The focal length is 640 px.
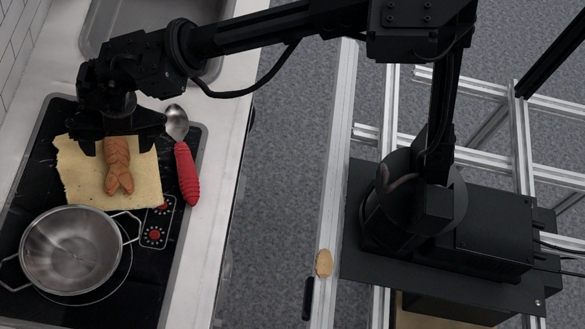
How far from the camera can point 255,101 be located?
161.1 cm

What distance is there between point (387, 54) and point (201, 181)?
0.378 meters

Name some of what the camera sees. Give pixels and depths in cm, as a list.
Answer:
- orange toy (118, 166): 71.7 cm
- spoon (175, 113): 78.7 cm
- silver metal wok (62, 247): 68.3 cm

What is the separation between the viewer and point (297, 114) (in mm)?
1620

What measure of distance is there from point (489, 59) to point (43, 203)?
1.466 metres

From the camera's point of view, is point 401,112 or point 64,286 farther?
point 401,112

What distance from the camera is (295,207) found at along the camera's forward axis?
1.495m

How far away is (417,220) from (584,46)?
158.8 cm

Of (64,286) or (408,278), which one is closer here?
(64,286)

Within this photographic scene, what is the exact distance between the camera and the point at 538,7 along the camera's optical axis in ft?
6.594

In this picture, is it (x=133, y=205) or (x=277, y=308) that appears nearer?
(x=133, y=205)

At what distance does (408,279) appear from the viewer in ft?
2.465

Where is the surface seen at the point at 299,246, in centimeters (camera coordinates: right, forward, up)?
(1.5, 144.9, -18.4)

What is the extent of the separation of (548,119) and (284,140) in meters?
0.767

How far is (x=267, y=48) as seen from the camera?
1.701m

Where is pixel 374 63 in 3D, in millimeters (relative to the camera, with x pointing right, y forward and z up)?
(223, 1756, 276)

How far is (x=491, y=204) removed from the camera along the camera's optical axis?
2.442 feet

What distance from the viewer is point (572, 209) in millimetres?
1662
